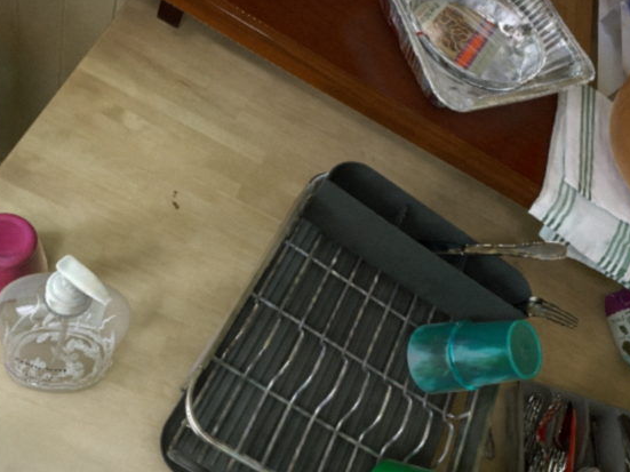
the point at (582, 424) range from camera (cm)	81.0
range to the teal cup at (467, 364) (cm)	64.6
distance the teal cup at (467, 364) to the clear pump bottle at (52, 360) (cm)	42.1
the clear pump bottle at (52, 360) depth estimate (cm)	48.9
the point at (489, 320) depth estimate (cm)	73.7
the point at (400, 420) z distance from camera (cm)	71.0
